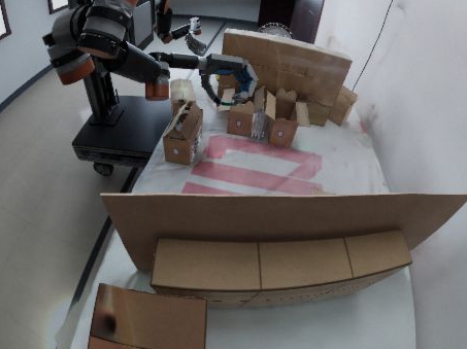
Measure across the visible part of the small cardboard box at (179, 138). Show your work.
Physical size ≈ 24.2 cm
Edge pixels: (172, 162), (190, 107)
Size in the image = sqrt((190 - 172)^2 + (162 - 107)^2) = 58 px
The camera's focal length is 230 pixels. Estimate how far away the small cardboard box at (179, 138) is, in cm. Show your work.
Distance = focal length * physical size / size in the image = 230 * 24.2 / 58 = 96.0 cm
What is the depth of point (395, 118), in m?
0.940
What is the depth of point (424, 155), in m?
0.695
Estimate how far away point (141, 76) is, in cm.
51.9
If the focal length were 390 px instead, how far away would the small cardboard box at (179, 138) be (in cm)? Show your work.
Distance = focal length * physical size / size in the image = 390 * 24.2 / 58 = 162.7 cm
